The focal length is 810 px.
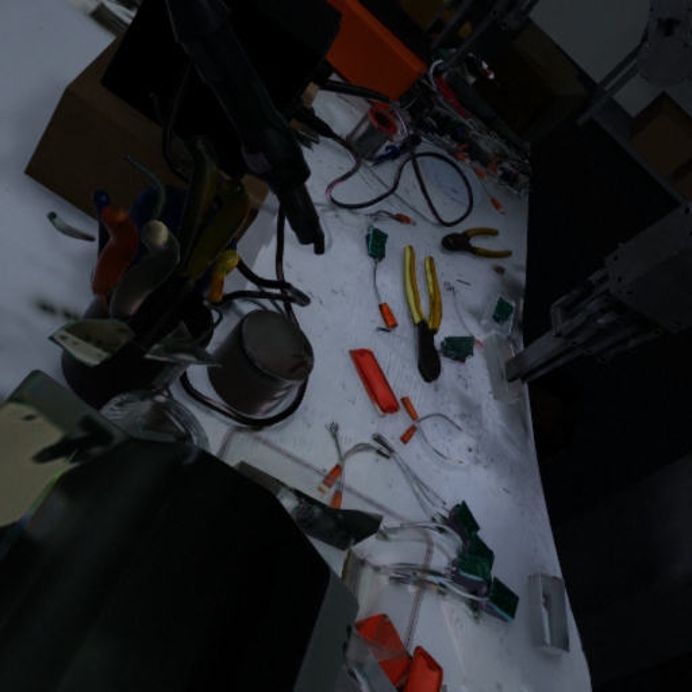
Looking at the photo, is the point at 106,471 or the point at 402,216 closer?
the point at 106,471

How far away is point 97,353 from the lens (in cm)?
47.9

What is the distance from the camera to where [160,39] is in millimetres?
586

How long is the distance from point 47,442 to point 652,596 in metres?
0.673

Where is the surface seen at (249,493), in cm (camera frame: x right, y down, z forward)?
(-5.2, 7.9, 43.4)

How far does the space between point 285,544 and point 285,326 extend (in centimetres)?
25.2

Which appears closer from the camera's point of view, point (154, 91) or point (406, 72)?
point (154, 91)

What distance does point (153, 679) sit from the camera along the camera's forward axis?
348 mm

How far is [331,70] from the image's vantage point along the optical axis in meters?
0.732

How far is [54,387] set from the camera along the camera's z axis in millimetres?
431

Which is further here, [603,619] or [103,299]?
[603,619]

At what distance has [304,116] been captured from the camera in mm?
725

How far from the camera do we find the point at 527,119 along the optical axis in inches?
51.38

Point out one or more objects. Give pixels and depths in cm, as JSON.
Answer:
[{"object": "grey driver case", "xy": [503, 389], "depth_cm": 73.1}, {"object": "yellow handled cable cutters", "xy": [464, 245], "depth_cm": 100.0}, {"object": "hot air gun", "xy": [275, 139], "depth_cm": 57.2}]

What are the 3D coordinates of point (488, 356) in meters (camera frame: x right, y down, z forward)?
(0.136, 0.010, 0.772)

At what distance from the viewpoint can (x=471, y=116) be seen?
50.06 inches

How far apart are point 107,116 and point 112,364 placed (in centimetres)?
19.9

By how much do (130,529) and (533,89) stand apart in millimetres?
1100
